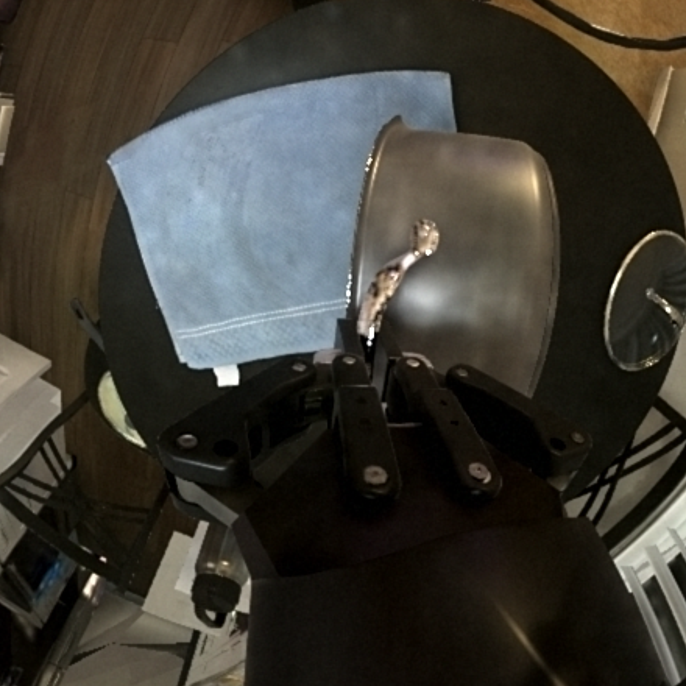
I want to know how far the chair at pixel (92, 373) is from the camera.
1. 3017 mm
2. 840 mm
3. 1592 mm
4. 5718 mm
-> 2
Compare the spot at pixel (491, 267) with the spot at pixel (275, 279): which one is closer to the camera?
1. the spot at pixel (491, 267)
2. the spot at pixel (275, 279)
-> 1
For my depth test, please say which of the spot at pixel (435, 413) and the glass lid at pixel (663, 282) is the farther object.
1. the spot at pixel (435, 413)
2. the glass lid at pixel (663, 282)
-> 2
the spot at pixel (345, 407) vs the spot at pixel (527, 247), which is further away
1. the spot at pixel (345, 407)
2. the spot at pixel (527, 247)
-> 2
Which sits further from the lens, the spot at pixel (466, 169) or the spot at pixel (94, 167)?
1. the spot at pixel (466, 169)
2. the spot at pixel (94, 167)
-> 2
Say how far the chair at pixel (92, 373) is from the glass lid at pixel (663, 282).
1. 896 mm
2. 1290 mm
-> 2
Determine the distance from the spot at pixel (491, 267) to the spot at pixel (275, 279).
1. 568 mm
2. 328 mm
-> 2
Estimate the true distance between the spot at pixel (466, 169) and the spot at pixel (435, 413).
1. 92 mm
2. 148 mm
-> 2
